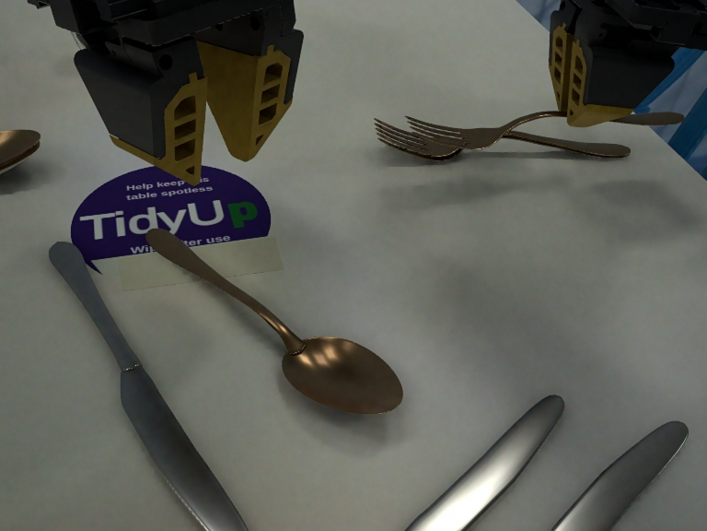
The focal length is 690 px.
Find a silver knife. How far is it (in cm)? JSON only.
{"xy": [515, 442], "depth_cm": 33.1}
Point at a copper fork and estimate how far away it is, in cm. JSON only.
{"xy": [494, 135], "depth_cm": 46.8}
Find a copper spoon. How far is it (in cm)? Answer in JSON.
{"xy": [318, 374], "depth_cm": 35.5}
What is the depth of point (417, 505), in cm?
30.7
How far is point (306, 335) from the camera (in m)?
0.377
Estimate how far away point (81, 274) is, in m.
0.390
